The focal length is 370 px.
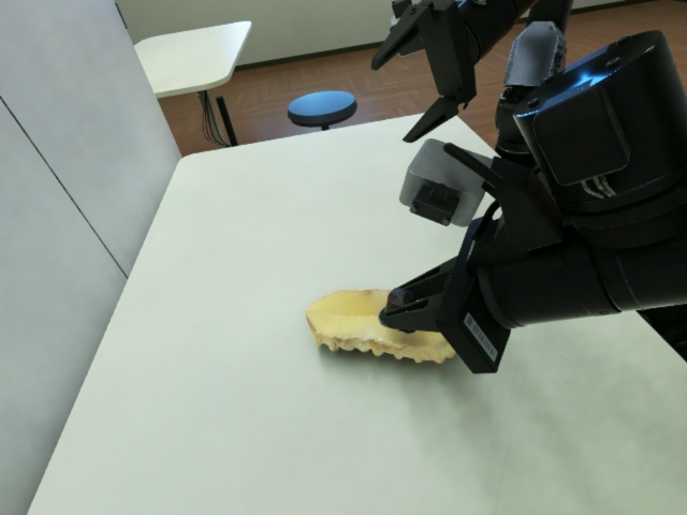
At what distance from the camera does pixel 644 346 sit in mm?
345

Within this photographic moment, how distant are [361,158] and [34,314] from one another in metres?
0.532

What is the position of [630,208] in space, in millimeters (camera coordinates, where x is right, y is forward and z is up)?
(120, 155, 20)

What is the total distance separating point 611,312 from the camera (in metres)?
0.193

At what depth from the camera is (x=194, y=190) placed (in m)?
0.679

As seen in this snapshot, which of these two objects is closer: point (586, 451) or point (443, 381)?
point (586, 451)

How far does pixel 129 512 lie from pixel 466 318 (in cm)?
30.1

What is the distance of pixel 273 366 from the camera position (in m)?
0.377

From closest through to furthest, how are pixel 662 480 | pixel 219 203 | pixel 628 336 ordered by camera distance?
pixel 662 480 < pixel 628 336 < pixel 219 203

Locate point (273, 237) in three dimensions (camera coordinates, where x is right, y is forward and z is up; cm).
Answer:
(-10.2, 54.1, 2.9)

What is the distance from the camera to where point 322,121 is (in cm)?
155.4

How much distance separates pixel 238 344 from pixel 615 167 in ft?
1.190

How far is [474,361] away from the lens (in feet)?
0.725

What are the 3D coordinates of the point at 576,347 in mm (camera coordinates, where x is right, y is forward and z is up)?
(222, 353, -85)

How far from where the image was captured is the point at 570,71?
0.172 m

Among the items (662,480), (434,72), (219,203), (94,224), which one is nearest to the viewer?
(662,480)

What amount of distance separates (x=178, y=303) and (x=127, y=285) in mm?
95

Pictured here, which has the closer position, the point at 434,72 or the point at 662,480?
the point at 662,480

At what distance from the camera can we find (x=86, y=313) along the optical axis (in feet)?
1.363

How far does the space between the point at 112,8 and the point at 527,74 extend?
0.687 m

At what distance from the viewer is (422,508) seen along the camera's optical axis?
27.1 centimetres

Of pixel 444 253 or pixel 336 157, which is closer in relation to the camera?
pixel 444 253

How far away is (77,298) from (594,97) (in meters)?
0.479
